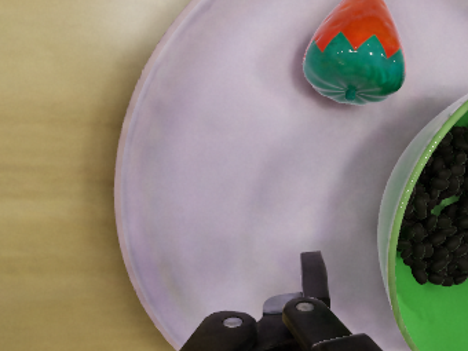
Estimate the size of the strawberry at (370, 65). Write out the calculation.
Actual size ≈ 4.4 cm
Opposite edges: (324, 19), (396, 90)
Size in pixels = √((396 - 324)² + (90 - 19)²) = 101 px
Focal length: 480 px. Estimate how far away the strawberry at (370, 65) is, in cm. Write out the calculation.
Distance from the camera = focal length × actual size / size in pixels = 480 × 4.4 / 101 = 20.9 cm
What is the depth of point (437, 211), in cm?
27.9
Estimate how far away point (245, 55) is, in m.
0.223
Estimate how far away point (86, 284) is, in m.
0.234
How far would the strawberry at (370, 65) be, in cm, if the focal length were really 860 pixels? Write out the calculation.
Distance from the camera = focal length × actual size / size in pixels = 860 × 4.4 / 101 = 37.5 cm
